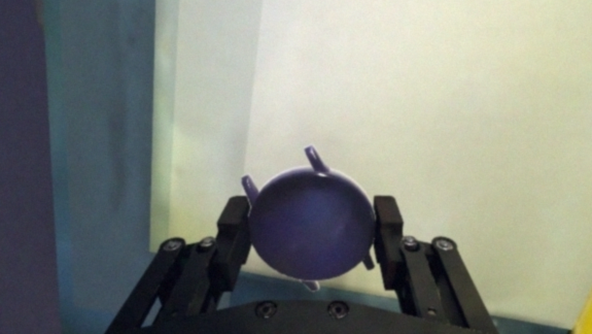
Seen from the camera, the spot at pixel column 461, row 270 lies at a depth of 3.2 inches.
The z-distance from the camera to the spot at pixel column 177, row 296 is 3.1 inches.
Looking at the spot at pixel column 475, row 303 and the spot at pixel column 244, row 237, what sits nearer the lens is the spot at pixel column 475, row 303.
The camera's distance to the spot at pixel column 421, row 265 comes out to 3.3 inches.
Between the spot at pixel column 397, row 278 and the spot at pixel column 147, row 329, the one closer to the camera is the spot at pixel column 147, row 329.
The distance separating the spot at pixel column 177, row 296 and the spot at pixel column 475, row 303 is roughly 2.9 inches.
